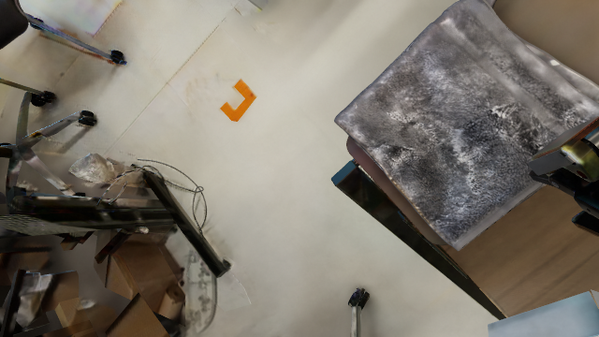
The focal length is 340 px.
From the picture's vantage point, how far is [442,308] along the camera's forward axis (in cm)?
106.9

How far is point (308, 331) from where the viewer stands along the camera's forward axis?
1211 millimetres

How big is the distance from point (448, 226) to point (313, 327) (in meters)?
1.044

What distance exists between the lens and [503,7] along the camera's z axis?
32.8cm

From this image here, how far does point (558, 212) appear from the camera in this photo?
0.401m

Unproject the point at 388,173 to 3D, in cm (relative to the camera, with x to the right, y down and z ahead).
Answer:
(8.5, 0.5, 32.7)

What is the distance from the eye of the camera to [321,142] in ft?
4.146

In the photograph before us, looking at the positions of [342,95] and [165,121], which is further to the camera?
[165,121]

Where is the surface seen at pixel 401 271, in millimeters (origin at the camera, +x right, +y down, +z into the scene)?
(331, 337, 1122)

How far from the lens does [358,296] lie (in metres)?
1.091

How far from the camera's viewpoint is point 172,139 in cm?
151.0

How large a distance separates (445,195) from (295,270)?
101.4cm

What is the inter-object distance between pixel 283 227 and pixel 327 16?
81.3 centimetres

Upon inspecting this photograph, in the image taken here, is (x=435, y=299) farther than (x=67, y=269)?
No

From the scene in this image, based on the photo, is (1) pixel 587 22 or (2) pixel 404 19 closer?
(1) pixel 587 22

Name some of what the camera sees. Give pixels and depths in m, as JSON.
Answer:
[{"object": "gray cloth", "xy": [466, 168], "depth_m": 0.311}]

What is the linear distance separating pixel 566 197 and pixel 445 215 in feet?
0.677

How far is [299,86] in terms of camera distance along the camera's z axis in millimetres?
1319
